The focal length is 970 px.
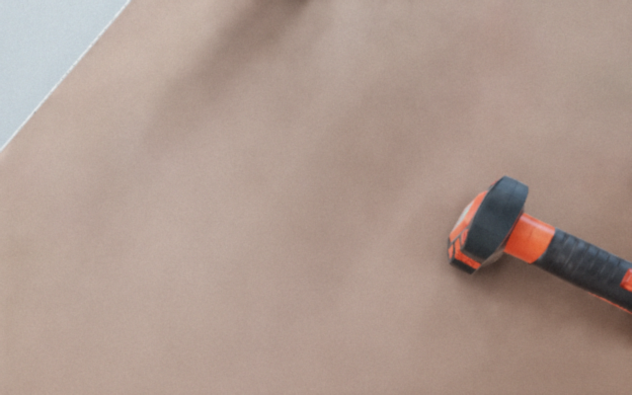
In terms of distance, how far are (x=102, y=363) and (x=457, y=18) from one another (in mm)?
461

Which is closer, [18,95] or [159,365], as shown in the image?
[159,365]

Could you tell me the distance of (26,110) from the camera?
79.80 inches

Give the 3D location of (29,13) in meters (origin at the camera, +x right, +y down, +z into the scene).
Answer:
(-0.634, -0.407, 2.136)

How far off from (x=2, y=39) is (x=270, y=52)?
1.346 metres

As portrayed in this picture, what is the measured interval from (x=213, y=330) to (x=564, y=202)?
32.5 centimetres

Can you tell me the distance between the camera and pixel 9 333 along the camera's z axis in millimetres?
933

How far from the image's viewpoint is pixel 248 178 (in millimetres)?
916

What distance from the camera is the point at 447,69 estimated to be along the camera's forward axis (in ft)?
2.930

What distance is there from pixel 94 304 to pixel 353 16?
1.228 feet

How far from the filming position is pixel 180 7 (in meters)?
1.027

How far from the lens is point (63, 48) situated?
6.763ft

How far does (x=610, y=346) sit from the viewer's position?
75.1 centimetres

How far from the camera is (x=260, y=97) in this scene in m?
0.948

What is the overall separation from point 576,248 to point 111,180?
474mm

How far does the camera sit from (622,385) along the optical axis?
737 millimetres

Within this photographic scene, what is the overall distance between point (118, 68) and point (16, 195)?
0.169 m

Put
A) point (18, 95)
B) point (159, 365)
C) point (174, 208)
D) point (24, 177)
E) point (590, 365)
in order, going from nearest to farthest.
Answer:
point (590, 365) < point (159, 365) < point (174, 208) < point (24, 177) < point (18, 95)

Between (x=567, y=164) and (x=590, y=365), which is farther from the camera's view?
(x=567, y=164)

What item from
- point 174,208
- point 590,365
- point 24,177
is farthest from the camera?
point 24,177

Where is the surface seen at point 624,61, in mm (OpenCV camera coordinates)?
(268, -118, 841)

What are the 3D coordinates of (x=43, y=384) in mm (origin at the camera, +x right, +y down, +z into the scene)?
(-253, 174, 898)

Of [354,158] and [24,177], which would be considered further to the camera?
[24,177]
